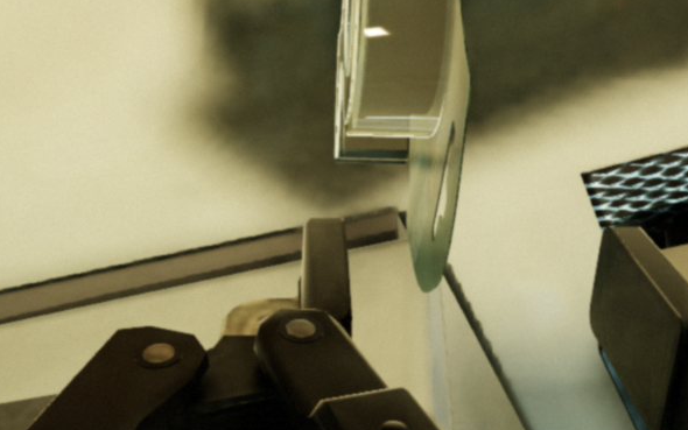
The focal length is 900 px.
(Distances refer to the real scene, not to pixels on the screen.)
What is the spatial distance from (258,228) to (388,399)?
0.271m

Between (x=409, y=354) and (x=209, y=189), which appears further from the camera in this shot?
(x=209, y=189)

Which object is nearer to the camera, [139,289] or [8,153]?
[8,153]

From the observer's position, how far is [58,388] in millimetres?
343

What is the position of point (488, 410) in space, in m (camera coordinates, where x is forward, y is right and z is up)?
(0.383, 0.061, -0.083)

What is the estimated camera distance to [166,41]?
280 mm

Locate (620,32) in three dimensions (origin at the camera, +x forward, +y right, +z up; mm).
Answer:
(280, 86, 57)

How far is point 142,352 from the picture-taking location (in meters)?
0.112

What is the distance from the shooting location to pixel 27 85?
0.295 m

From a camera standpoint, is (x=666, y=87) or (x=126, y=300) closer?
(x=666, y=87)

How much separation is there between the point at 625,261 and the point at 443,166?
58 mm

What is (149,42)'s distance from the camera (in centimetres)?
28.0

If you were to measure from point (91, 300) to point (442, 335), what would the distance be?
15.1 cm

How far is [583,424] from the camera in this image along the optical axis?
1.777 ft

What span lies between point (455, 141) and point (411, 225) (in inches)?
2.90

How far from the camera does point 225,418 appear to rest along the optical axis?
11.4cm

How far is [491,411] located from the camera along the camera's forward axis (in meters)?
0.391
